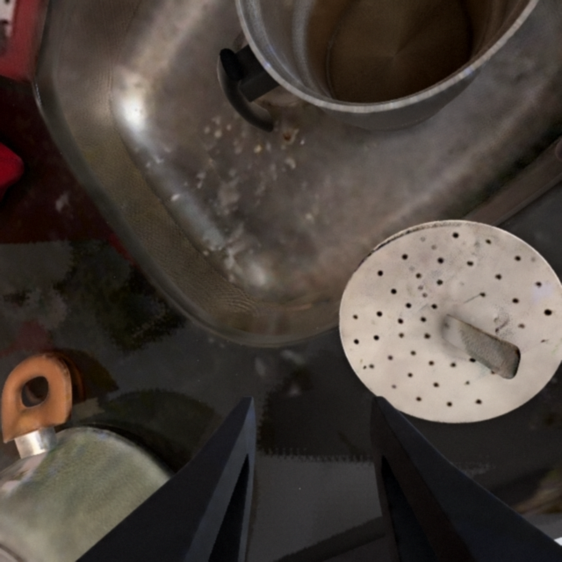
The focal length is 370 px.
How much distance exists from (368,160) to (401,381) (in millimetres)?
183

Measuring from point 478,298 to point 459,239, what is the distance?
3.4 cm

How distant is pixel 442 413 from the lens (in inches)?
8.54

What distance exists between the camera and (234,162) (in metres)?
0.341

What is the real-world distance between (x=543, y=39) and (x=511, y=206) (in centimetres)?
14.2

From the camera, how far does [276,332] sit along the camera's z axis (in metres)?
0.270

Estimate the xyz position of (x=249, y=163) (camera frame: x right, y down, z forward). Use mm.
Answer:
(-29, -108, 338)

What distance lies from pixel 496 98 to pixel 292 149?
16.0 cm

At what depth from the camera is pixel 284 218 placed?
33.6 centimetres

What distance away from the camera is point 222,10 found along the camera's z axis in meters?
0.319

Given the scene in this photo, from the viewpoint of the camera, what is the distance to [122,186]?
0.998ft

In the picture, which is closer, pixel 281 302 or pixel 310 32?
pixel 310 32

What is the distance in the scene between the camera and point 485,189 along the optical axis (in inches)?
10.59

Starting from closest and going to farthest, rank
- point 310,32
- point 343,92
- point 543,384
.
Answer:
point 543,384, point 310,32, point 343,92

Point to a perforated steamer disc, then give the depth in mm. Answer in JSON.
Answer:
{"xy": [437, 286], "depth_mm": 206}

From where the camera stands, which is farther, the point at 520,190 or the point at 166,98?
the point at 166,98

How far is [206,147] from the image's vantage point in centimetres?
34.6

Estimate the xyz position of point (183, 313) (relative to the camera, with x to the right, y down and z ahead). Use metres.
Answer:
(-0.070, 0.024, 0.263)
